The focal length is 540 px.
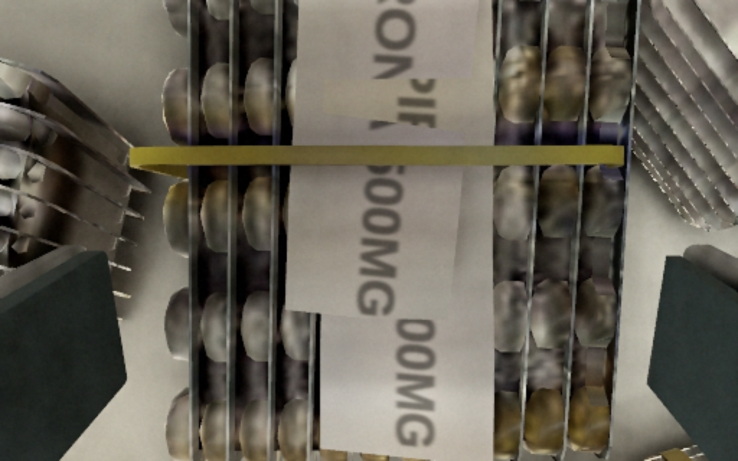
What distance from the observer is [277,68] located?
0.254ft

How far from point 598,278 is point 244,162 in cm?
5.5

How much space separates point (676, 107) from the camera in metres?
0.088

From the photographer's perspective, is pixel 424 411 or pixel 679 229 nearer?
pixel 424 411

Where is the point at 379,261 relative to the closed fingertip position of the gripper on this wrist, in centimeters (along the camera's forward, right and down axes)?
(-0.3, 0.0, -0.9)

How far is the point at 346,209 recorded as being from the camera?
0.075m

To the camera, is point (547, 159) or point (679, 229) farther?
point (679, 229)

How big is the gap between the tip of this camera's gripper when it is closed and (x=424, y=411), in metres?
0.015

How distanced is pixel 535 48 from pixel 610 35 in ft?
0.036

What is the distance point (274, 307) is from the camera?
0.082m

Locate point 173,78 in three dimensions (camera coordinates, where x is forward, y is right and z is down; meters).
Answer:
(0.079, -0.029, -0.023)

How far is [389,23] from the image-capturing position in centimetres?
7.3

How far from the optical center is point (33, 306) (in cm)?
6.1

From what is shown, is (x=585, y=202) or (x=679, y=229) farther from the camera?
(x=679, y=229)

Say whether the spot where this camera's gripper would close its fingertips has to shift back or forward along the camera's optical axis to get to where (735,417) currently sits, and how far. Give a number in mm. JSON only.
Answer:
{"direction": "back", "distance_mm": 20}

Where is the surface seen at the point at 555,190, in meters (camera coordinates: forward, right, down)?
(0.078, 0.027, -0.006)

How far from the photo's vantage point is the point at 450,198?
0.074 meters

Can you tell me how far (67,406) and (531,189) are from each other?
0.069 m

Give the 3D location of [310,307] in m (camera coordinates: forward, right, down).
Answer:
(0.078, -0.008, 0.011)

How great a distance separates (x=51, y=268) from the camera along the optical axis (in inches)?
2.74

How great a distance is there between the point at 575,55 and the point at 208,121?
54mm

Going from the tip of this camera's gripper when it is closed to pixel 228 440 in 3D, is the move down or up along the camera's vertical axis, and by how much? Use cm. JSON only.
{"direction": "down", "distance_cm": 2.0}

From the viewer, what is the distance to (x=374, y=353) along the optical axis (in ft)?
0.255

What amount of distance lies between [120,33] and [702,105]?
10.9 centimetres
